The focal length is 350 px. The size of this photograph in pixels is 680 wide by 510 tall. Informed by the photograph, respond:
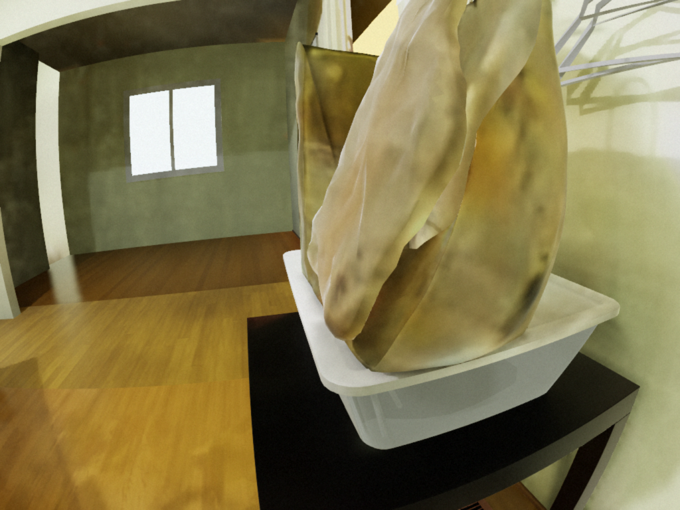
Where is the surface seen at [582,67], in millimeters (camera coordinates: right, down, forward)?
(376, -291, 404)

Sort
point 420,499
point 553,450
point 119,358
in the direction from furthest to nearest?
point 119,358 → point 553,450 → point 420,499

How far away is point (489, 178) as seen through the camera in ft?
0.780

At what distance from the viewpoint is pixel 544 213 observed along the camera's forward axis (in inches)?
9.90

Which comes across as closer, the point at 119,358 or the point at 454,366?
the point at 454,366

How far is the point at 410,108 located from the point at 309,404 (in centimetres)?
39.3

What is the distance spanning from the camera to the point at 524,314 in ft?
0.951

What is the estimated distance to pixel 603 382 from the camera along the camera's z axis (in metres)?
0.412

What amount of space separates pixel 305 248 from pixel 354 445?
32.2 cm

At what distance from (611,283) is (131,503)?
1.179 meters

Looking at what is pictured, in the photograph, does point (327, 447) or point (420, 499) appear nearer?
point (420, 499)

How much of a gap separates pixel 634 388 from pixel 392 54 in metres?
0.561

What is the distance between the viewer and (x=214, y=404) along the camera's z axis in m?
1.130

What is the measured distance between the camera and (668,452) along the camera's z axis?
12.62 inches

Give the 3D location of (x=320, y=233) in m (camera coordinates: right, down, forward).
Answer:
(-0.021, -0.023, 0.383)

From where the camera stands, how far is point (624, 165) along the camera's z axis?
1.373 feet

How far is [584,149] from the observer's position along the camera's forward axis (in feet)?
1.626
